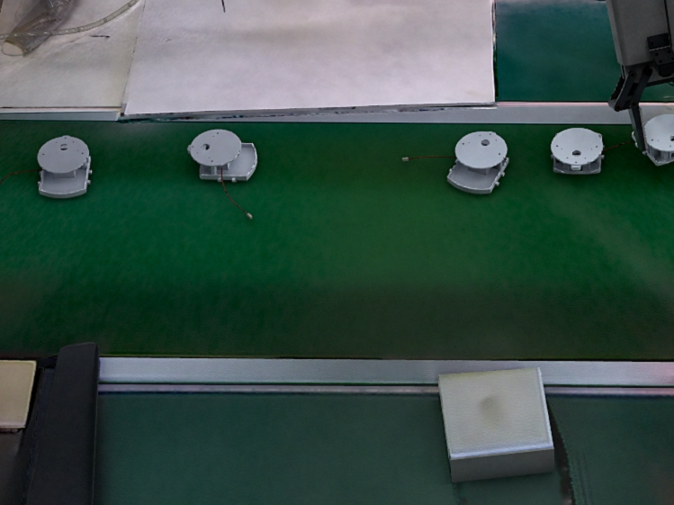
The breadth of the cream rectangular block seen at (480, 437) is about 0.12 meters.
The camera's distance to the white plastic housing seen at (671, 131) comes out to 3.42 meters.
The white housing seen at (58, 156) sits 3.48 meters from the camera.
